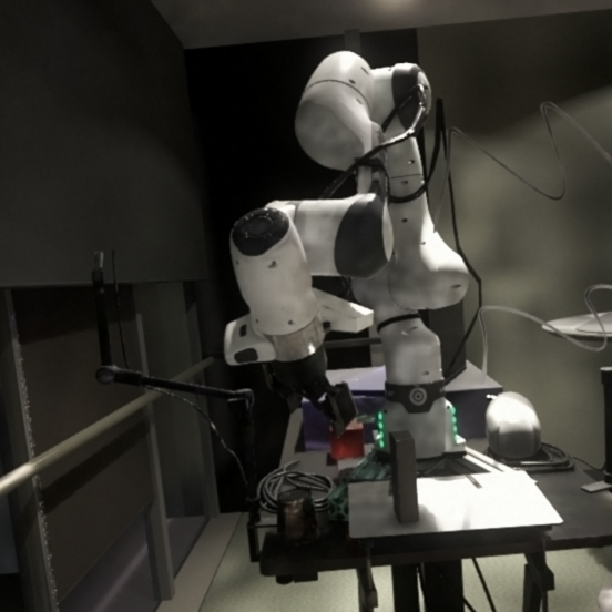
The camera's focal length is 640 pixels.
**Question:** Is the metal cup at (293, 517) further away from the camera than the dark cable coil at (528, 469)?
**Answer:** no

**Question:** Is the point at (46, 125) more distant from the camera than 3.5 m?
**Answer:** no

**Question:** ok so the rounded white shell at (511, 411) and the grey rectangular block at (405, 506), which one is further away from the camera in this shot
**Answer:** The rounded white shell lies farther out.

